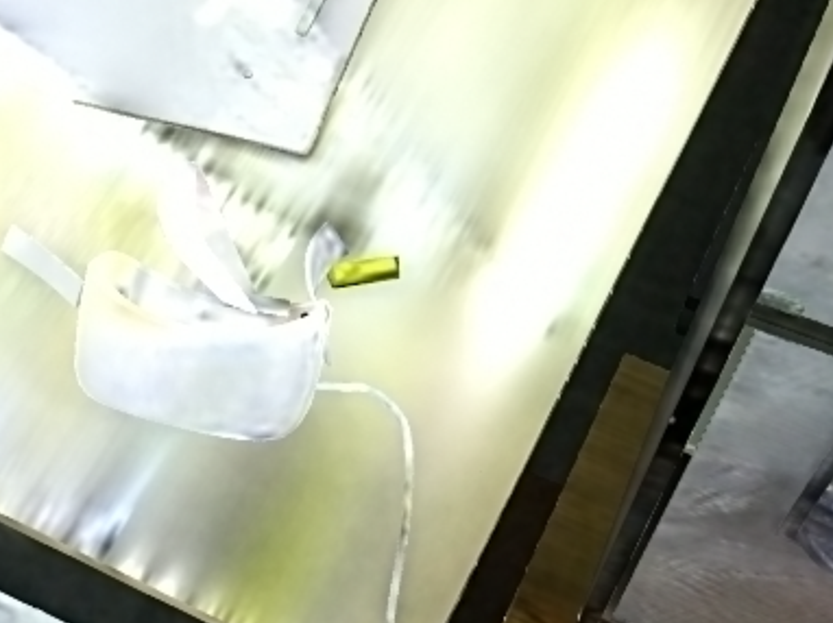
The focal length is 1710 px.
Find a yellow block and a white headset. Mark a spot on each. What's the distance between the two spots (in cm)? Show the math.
Yellow block: pixel (345, 271), depth ≈ 127.7 cm
White headset: pixel (171, 336), depth ≈ 114.3 cm
Offset across the image ≈ 13.4 cm
Depth offset = 127.7 − 114.3 = 13.4 cm
Straight-line distance = √(offset across the image² + depth offset²) = √(13.4² + 13.4²) = 19.0 cm
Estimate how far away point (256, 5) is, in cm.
139.6
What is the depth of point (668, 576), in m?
1.336
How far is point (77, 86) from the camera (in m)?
1.360
